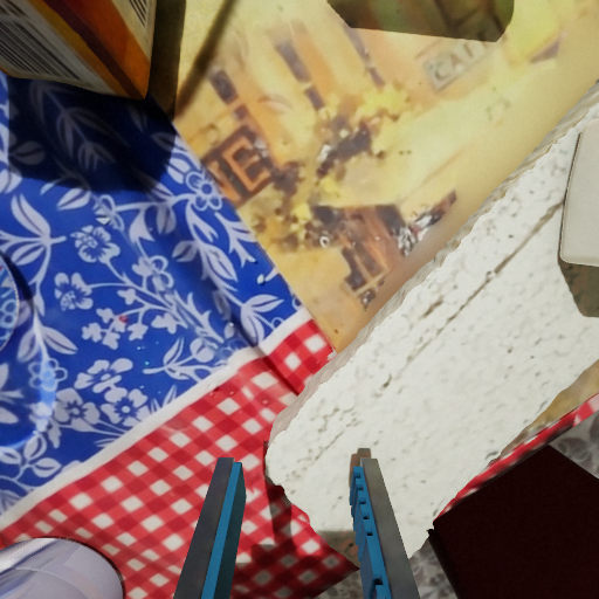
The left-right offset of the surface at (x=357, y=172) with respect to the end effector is three centimetres to the right.
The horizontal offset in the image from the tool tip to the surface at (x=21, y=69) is twelve centimetres to the left.
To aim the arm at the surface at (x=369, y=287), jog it four centimetres to the right and five centimetres up.
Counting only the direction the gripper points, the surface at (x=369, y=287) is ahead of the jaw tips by seven centimetres.
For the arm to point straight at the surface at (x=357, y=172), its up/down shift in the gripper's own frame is eleven centimetres up.
